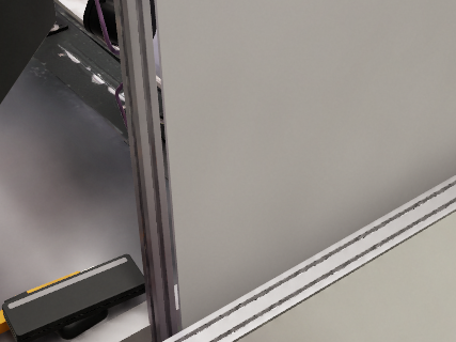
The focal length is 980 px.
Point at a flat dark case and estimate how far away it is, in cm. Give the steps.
Location: (60, 313)
Edge pixels: (8, 326), (139, 270)
Size in the image = sqrt((139 - 8)^2 + (326 - 270)^2) = 142 px
True size: about 19.7 cm
Distance from the camera = focal length * true size / size in the image = 980 * 19.7 / 142 = 136.0 cm
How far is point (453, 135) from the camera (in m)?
1.605
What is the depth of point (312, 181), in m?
1.426
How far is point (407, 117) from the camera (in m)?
1.502
